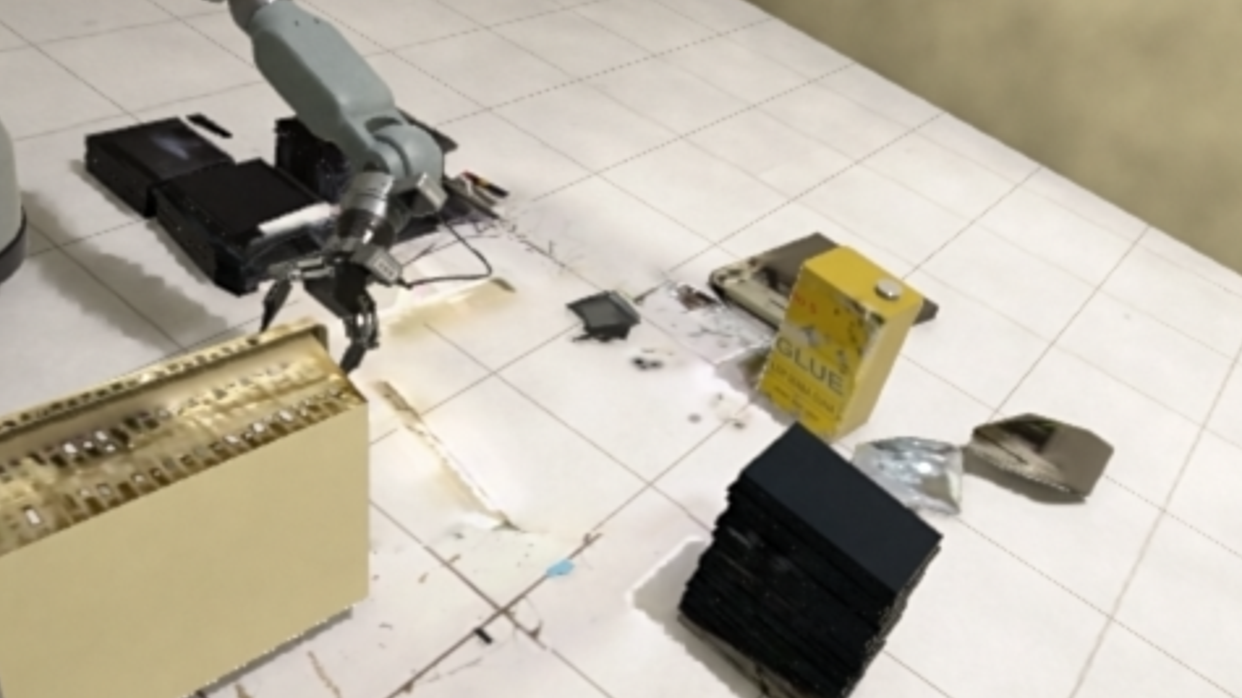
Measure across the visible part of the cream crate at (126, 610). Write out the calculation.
Actual span: about 32.0 cm
Edges: (95, 386), (196, 689)
Apparent span = sqrt((196 - 95)^2 + (689 - 386)^2) = 319 px
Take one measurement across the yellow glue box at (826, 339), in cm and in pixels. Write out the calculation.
Actual span: about 18.2 cm
Edges: (782, 319), (891, 369)
Apparent span = sqrt((891 - 782)^2 + (369 - 319)^2) = 120 px
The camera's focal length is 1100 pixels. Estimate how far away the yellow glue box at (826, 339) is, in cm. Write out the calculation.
Depth = focal length * actual span / apparent span = 1100 * 18.2 / 120 = 166.8 cm
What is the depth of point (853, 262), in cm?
166.3
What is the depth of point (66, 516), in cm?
92.5
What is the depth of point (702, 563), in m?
1.320
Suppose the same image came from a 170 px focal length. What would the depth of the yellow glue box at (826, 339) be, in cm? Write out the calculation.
Depth = focal length * actual span / apparent span = 170 * 18.2 / 120 = 25.8 cm
